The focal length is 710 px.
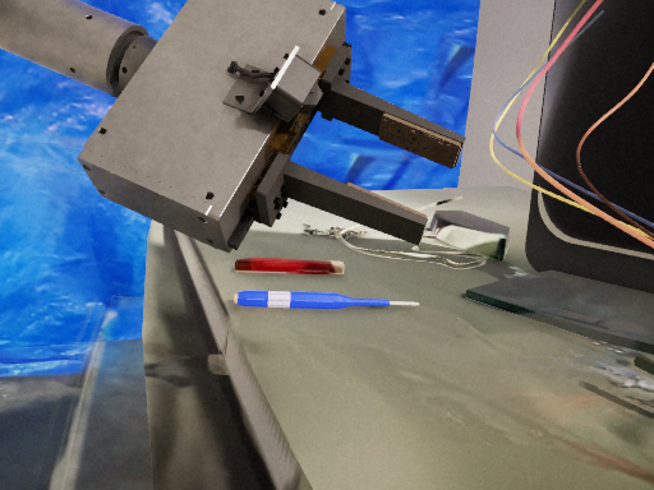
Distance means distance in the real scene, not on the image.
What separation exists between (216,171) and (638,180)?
15.61 inches

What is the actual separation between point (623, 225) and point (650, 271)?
0.442 metres

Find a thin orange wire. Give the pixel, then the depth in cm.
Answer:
[613,221], 31.1 cm

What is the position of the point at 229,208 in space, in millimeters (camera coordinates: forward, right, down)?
(355, -49, -18)

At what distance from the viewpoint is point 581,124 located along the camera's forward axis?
62.0 centimetres

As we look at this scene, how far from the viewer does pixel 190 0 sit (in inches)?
15.76

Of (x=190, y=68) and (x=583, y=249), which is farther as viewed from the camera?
(x=583, y=249)

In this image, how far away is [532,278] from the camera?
0.736 meters

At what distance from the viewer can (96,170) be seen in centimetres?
36.3

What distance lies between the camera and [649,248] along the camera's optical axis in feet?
2.133

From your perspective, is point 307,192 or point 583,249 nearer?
point 307,192

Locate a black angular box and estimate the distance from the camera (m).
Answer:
(457, 235), 0.898 m

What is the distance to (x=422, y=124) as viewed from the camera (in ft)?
1.241

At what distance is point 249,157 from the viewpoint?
1.181 feet

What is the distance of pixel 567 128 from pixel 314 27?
0.335m

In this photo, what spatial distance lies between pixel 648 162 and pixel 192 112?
0.389m

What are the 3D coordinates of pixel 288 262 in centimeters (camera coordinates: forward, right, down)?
(72.4, -4.0, 1.8)

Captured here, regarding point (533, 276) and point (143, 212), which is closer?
point (143, 212)

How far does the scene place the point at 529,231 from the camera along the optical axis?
796 mm
